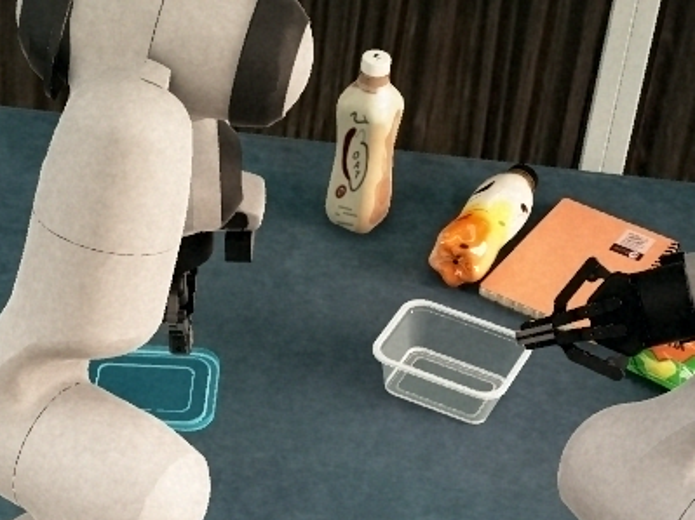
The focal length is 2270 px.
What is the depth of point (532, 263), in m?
2.508
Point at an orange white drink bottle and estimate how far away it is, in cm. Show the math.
Position in the image: (497, 206)
Edge pixels: (463, 209), (506, 243)
Size in the image = sqrt((506 - 463)^2 + (243 - 209)^2) = 55 px
True size: about 6.0 cm
Distance = focal length * true size / size in the image = 2270 * 6.0 / 55 = 247.6 cm
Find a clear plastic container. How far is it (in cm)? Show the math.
Position in the image: (424, 348)
Edge pixels: (379, 335), (510, 383)
Size in the image = sqrt((510 - 379)^2 + (383 - 335)^2) = 140 px
True size: about 14.4 cm
Distance = focal length * true size / size in the image = 2270 * 14.4 / 140 = 233.5 cm
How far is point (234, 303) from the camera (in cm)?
243.9
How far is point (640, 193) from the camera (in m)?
2.648
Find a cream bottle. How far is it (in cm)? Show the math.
Position in the image: (371, 106)
Edge pixels: (336, 148), (393, 154)
Size in the image = sqrt((393 - 336)^2 + (154 - 148)^2) = 57 px
True size: about 6.5 cm
Distance = focal length * true size / size in the image = 2270 * 6.5 / 57 = 258.9 cm
